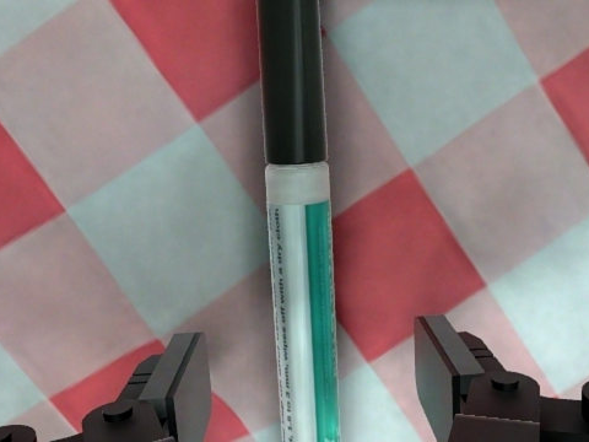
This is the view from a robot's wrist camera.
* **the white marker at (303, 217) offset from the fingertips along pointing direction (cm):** 0.8
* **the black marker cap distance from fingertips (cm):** 6.8
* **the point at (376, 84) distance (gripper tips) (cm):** 7.4
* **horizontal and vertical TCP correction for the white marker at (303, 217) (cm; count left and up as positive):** [0.2, 3.5]
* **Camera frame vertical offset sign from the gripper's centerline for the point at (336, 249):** up
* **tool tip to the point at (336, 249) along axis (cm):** 2.3
